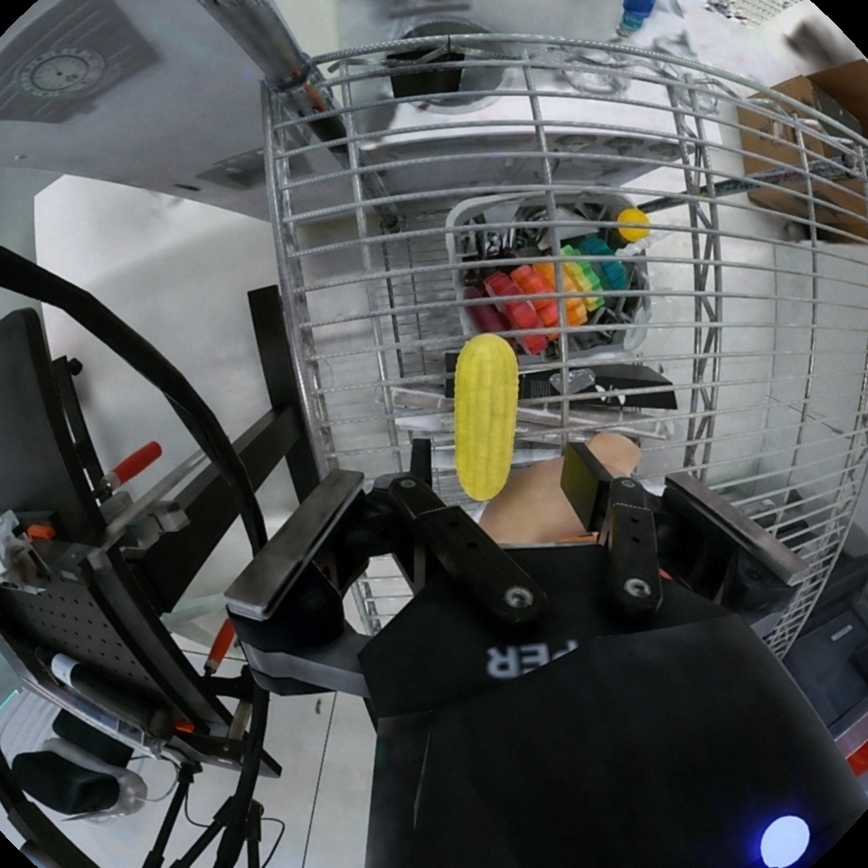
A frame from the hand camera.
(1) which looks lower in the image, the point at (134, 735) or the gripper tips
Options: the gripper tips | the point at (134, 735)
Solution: the point at (134, 735)
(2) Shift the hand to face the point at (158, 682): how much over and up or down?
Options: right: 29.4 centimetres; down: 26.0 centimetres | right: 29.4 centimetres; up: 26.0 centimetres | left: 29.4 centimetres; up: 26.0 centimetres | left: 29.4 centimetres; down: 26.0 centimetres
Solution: left: 29.4 centimetres; down: 26.0 centimetres
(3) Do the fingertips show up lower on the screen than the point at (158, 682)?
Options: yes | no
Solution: no
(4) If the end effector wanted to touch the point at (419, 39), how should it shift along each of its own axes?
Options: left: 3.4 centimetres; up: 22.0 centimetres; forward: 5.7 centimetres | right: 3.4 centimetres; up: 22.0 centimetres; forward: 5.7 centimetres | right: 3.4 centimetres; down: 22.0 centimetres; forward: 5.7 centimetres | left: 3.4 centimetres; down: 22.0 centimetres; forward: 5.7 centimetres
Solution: left: 3.4 centimetres; up: 22.0 centimetres; forward: 5.7 centimetres
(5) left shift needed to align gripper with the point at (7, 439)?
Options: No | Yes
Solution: Yes
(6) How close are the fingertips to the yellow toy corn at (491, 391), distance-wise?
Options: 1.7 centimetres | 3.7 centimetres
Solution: 3.7 centimetres
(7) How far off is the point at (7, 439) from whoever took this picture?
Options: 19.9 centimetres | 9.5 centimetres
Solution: 19.9 centimetres
